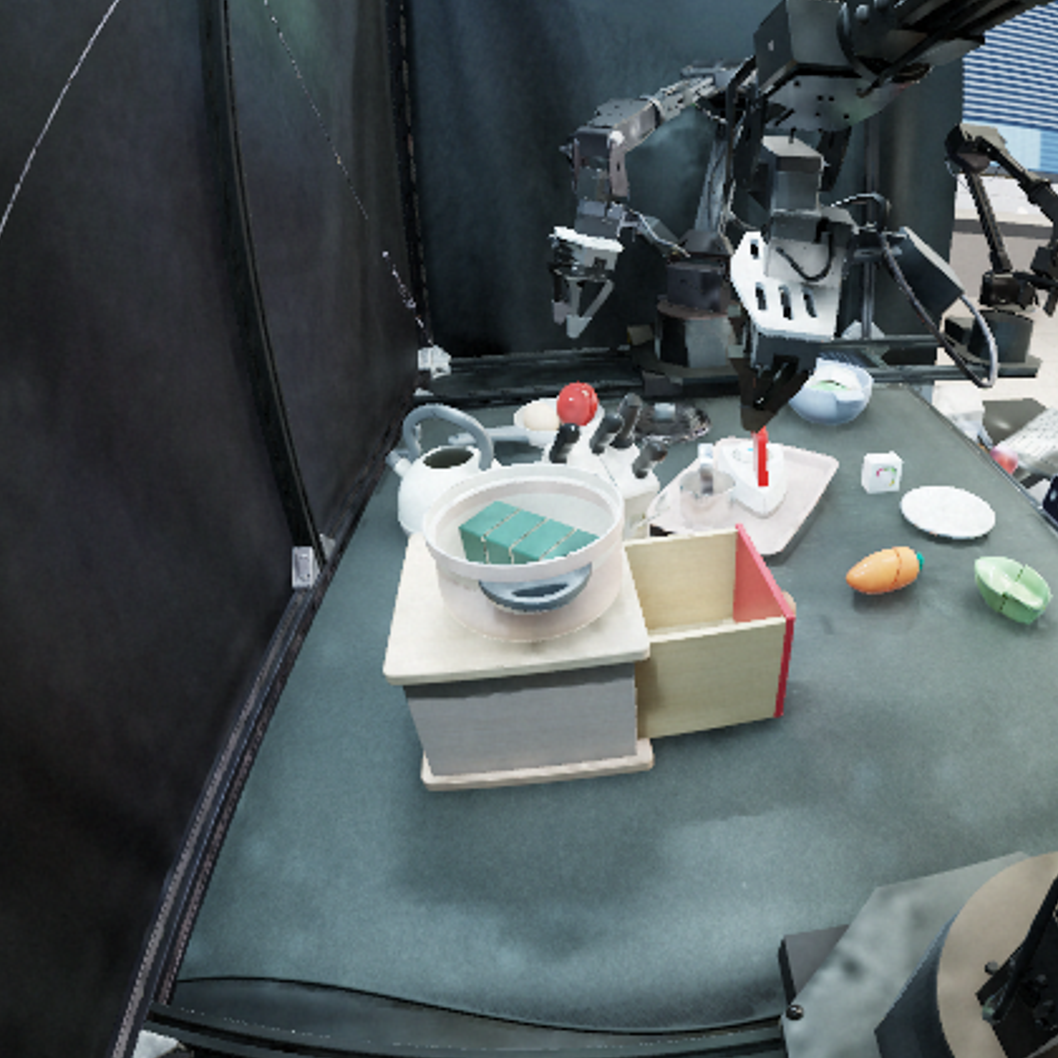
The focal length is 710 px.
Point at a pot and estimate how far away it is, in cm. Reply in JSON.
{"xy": [590, 505], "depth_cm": 44.4}
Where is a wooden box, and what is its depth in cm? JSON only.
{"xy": [568, 693], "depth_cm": 38.8}
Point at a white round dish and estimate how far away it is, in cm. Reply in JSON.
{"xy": [966, 522], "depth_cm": 65.7}
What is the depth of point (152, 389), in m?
0.38
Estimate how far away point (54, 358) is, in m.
0.28
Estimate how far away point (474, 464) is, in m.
0.68
